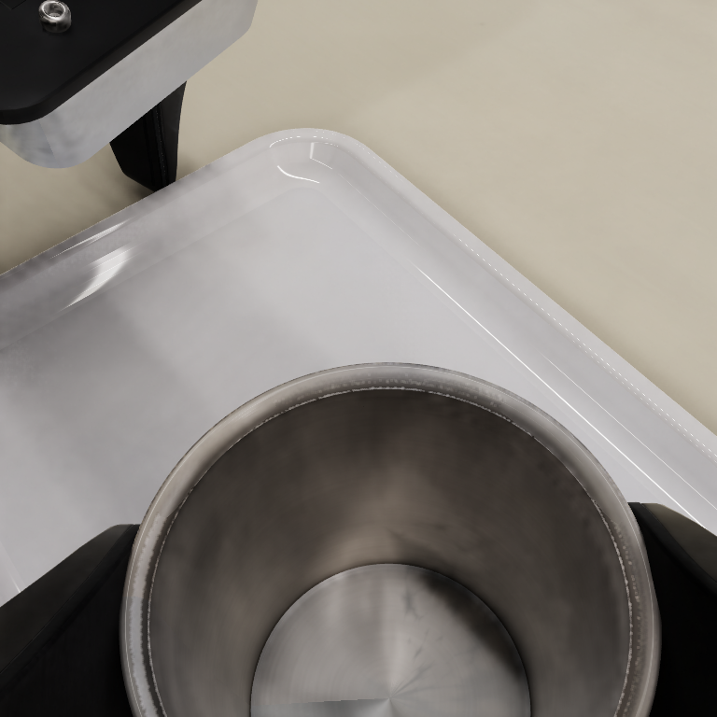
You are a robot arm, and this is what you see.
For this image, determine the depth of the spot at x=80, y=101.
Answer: 154mm
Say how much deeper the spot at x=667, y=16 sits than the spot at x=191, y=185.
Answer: 71mm
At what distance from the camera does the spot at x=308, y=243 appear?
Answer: 294mm
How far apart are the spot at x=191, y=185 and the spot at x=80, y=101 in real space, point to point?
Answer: 145mm
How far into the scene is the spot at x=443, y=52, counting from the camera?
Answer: 359mm
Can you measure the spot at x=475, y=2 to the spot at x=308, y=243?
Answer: 165mm
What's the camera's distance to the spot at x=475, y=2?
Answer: 380mm
